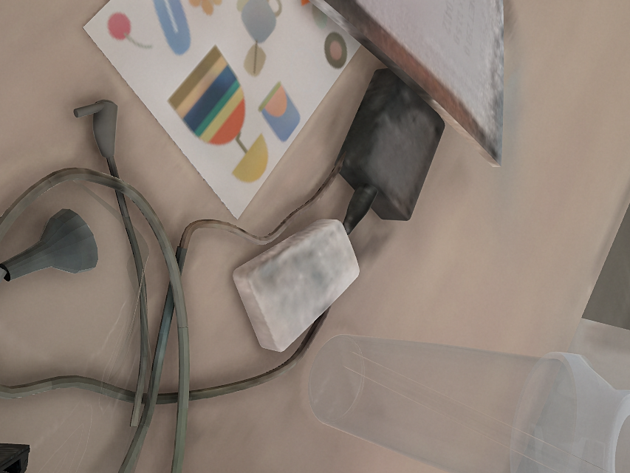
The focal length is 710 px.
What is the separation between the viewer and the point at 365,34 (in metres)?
0.506

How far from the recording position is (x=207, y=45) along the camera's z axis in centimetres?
43.8

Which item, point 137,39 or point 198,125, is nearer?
point 137,39

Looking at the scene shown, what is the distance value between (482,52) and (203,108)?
0.297 metres

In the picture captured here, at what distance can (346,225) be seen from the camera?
52.6 centimetres

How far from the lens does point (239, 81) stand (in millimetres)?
460

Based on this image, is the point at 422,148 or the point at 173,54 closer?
the point at 173,54

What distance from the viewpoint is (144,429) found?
1.317 ft

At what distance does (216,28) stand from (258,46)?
0.037 meters

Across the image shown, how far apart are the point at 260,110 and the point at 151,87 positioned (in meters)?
0.087

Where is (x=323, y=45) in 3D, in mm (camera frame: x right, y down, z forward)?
(6, -139, 519)

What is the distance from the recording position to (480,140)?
58.8cm

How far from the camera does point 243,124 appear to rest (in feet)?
1.523

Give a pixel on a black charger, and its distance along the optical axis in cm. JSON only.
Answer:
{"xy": [391, 172], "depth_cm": 54.6}

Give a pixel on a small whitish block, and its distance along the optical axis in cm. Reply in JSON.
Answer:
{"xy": [289, 307], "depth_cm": 48.0}

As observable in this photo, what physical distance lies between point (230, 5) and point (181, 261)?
0.165 m

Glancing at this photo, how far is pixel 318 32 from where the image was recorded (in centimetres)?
51.4

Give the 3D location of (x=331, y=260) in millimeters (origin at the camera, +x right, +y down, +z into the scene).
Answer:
(12, 17, 510)

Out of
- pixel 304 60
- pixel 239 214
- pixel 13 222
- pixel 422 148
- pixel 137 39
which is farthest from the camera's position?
pixel 422 148
